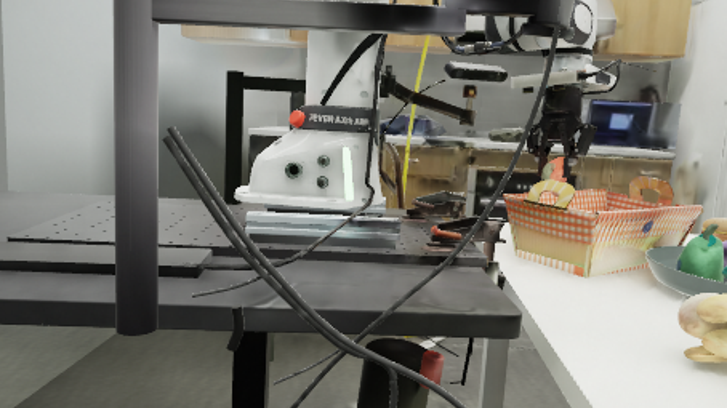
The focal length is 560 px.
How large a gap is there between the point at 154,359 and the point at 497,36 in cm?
178.6

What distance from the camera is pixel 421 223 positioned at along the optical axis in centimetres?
96.0

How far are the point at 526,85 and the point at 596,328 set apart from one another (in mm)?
565

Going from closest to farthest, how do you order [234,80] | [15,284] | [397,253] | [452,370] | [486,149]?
[15,284] → [397,253] → [234,80] → [452,370] → [486,149]

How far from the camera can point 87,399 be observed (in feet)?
6.07

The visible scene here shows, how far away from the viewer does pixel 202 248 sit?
689mm

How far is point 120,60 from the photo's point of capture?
431mm

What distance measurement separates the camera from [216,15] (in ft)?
1.44

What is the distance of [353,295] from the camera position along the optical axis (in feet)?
1.94

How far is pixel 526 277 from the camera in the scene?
80.1 centimetres

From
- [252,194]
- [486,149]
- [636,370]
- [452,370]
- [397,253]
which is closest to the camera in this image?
[636,370]

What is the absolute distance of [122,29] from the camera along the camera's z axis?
42.7 cm

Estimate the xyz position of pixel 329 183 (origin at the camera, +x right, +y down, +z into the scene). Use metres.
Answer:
(-0.049, -0.029, 0.792)

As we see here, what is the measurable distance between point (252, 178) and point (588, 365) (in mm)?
505

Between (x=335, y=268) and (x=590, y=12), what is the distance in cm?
69.7

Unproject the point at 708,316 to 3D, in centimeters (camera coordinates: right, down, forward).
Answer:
(30.9, 10.0, 50.9)

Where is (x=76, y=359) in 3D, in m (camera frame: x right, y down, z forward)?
(-1.093, 0.590, 2.124)

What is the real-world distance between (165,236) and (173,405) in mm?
1310

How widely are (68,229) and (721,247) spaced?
87.2 centimetres

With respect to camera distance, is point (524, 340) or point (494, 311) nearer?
point (494, 311)

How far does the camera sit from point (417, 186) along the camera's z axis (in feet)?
9.43

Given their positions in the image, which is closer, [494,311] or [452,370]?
[494,311]

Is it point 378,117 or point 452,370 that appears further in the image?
point 452,370
